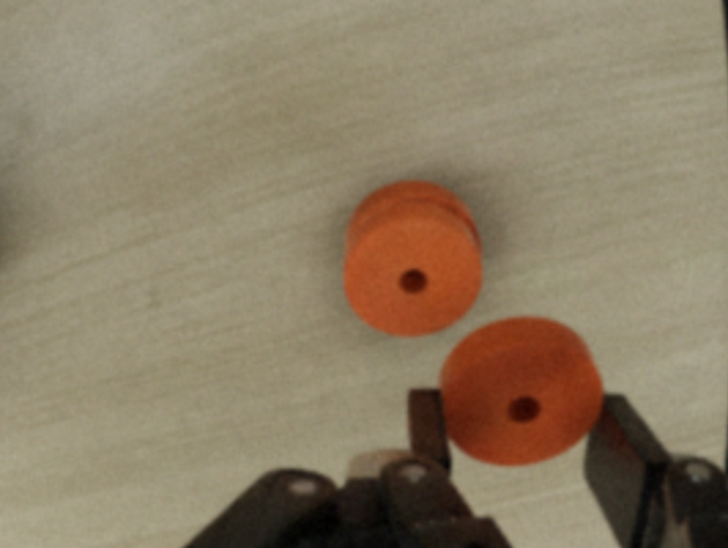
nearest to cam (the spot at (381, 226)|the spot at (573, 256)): the spot at (381, 226)
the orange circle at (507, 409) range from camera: 16 cm
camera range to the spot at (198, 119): 19 cm
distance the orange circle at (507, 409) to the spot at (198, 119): 11 cm
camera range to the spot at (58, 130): 19 cm
